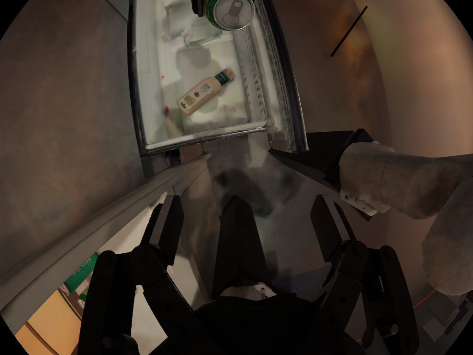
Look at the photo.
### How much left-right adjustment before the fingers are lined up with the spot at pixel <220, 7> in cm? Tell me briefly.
About 2.8 cm left.

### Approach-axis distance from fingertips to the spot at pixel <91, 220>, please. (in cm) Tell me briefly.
Something like 3.2 cm.

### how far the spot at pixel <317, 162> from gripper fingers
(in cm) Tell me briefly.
My estimate: 44.8 cm.

